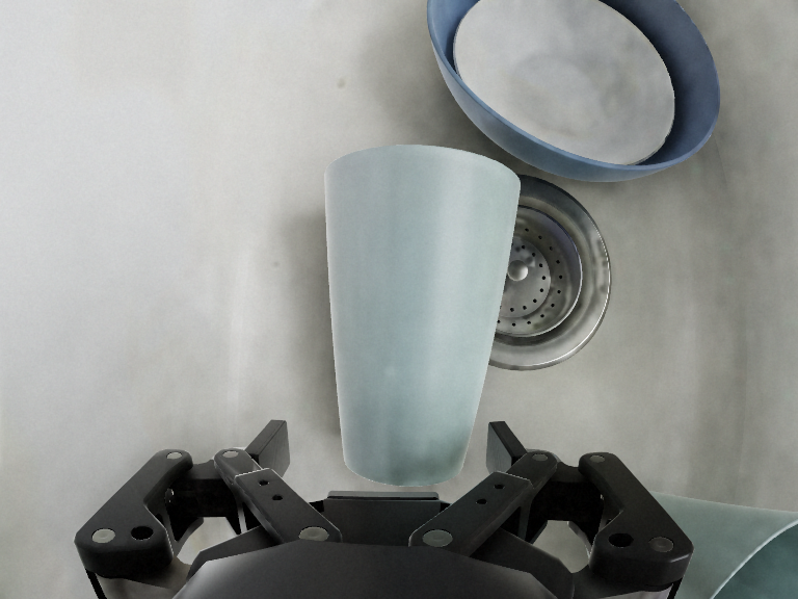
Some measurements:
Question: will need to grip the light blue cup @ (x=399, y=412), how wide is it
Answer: ~0.067 m

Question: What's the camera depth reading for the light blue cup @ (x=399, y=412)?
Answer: ~0.143 m

